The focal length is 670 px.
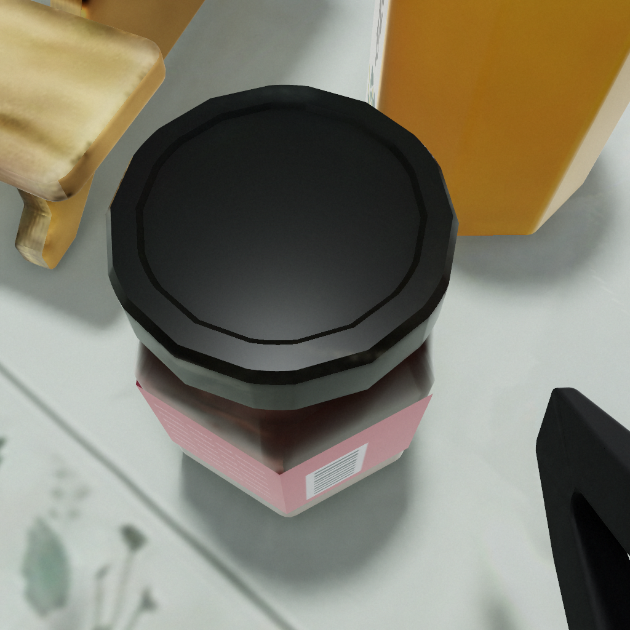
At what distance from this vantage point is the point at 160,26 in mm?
209

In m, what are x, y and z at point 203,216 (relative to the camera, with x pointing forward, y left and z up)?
(0.106, 0.018, 0.016)

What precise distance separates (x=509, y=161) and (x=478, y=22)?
0.139 feet

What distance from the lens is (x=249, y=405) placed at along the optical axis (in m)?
0.103

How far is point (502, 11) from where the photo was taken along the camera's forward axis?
132mm

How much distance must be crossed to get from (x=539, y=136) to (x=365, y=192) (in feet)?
0.245

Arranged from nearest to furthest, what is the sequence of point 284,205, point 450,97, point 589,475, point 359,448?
point 589,475 < point 284,205 < point 359,448 < point 450,97

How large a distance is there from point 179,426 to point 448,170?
0.311ft

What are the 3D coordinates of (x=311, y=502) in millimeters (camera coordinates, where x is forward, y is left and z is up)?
(161, 1, -45)

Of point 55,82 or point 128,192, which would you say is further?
point 55,82

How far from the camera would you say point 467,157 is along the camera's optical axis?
0.169 metres

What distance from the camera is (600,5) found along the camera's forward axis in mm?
130

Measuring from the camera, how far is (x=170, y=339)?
0.316 ft

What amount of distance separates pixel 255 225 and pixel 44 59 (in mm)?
93

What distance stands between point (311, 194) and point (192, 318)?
28 millimetres

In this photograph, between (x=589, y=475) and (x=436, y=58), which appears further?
(x=436, y=58)

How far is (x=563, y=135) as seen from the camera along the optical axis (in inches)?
6.39

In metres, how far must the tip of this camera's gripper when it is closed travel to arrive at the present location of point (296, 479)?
0.033

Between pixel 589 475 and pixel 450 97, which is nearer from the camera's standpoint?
pixel 589 475

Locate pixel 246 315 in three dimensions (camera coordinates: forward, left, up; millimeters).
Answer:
(99, 10, 0)

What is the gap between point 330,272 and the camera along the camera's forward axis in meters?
0.102

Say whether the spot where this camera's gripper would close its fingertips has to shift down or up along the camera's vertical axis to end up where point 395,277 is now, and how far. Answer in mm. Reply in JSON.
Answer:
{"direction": "up", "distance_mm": 21}

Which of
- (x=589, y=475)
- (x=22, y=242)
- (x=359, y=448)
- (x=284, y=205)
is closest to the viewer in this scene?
(x=589, y=475)

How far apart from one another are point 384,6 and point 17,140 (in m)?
0.091

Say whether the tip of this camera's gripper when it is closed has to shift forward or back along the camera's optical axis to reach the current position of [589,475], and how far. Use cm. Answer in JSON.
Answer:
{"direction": "back", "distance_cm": 1.7}

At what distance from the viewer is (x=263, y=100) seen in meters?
0.117

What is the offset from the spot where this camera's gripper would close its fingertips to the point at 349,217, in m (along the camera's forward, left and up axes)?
(0.003, -0.014, 0.031)
